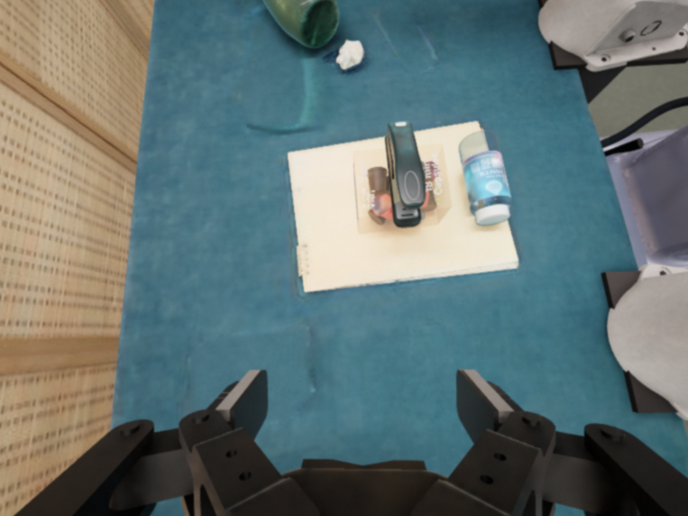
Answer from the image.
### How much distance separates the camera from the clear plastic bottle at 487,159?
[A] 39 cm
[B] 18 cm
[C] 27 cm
[A]

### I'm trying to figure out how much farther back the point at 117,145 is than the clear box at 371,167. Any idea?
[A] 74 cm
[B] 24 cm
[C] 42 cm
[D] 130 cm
[C]

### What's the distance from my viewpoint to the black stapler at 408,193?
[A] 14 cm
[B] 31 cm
[B]

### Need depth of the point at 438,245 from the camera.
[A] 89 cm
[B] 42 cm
[B]

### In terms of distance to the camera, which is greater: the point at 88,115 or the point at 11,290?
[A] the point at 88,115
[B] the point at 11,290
[A]

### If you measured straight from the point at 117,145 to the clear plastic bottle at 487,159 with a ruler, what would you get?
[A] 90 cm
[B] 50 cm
[A]

